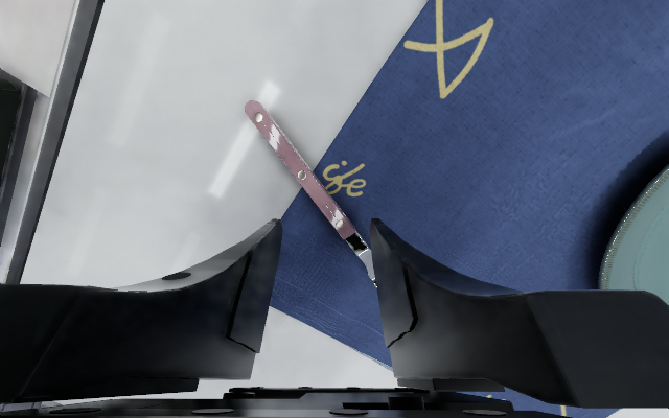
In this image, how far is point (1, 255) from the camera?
0.686 feet

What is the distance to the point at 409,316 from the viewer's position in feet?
0.262

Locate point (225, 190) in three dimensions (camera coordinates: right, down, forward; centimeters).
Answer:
(-8.4, -1.4, 18.5)

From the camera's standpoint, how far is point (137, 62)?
155 millimetres

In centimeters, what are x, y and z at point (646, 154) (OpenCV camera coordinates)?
(22.2, -3.9, 17.1)

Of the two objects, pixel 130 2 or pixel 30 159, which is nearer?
pixel 130 2

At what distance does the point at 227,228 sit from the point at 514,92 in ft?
0.749

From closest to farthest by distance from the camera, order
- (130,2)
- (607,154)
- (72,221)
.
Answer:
(130,2)
(607,154)
(72,221)

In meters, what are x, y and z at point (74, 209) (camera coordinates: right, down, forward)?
(-0.207, 0.000, 0.192)

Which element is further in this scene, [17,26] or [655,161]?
[655,161]

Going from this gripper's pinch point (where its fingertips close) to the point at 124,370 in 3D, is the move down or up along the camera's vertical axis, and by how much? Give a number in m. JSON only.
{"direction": "down", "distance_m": 0.025}

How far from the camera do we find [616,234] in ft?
0.558

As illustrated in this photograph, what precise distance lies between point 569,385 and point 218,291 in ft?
0.261

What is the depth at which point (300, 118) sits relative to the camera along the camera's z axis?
16.6 cm

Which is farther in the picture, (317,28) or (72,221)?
(72,221)

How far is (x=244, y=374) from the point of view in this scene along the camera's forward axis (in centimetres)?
10.1

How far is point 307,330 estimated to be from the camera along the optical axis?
233 mm

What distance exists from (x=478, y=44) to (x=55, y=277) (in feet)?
1.246

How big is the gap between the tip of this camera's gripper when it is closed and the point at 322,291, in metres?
0.101

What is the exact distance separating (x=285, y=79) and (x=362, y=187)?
9.0 centimetres

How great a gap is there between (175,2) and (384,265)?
0.639 feet

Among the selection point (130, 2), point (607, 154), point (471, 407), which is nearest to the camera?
point (471, 407)

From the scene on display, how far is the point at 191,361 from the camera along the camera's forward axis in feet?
0.206

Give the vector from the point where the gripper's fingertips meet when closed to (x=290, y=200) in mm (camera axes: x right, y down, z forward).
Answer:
(-29, -11, 45)

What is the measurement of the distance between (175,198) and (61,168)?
0.275 ft

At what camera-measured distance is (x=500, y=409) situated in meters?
0.065

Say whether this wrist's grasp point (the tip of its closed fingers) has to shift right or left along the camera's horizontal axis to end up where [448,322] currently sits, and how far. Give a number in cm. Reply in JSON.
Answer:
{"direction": "right", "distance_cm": 3.2}
